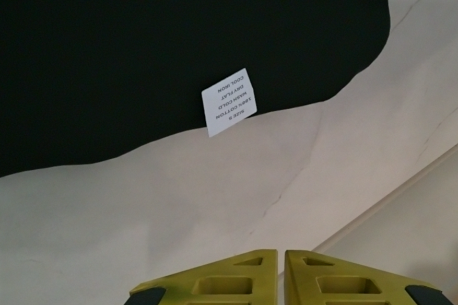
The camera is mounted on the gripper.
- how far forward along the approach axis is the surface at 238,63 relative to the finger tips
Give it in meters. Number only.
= 0.15
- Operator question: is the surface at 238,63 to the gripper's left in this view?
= yes
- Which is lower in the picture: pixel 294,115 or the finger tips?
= the finger tips
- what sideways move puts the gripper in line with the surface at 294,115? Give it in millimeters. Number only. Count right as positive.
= +15
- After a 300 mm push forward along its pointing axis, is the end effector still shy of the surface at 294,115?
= no
